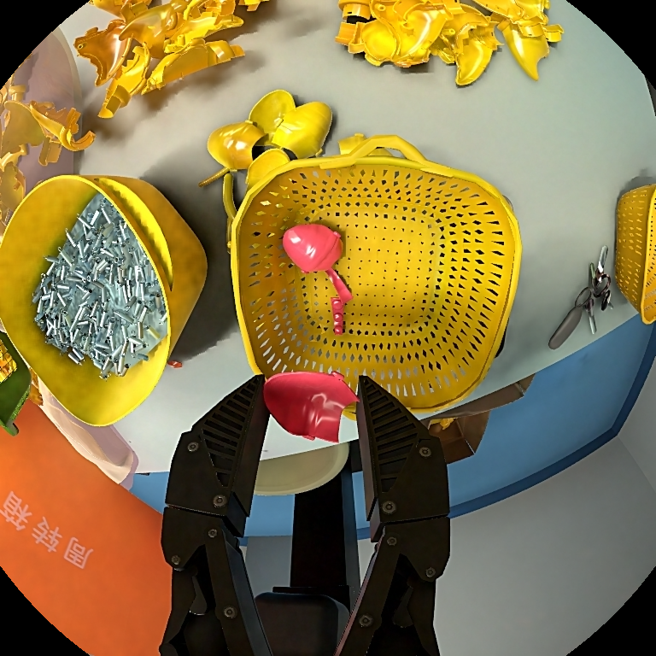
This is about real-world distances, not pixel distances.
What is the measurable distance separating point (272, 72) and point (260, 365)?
22.4cm

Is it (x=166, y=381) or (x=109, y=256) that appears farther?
(x=166, y=381)

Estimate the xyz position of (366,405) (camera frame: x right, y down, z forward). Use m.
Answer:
(0.017, 0.034, 0.118)

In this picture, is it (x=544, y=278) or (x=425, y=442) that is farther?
(x=544, y=278)

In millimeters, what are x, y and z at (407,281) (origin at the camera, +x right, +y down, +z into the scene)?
(65, -38, 218)

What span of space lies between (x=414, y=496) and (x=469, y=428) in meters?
1.200

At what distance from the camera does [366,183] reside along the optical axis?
0.154 m

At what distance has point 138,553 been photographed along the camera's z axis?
373 mm

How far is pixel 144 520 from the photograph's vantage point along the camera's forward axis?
0.445 metres

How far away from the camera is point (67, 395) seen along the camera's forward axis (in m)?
0.181

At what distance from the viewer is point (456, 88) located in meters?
0.147

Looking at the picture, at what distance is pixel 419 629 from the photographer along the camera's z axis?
1.61 inches

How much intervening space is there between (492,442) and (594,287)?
5.694 feet

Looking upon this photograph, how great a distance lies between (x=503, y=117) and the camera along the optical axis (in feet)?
0.508

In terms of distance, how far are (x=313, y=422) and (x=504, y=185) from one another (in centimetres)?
23.9

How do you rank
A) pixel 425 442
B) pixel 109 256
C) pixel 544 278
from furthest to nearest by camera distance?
1. pixel 544 278
2. pixel 109 256
3. pixel 425 442

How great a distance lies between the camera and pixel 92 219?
144 mm

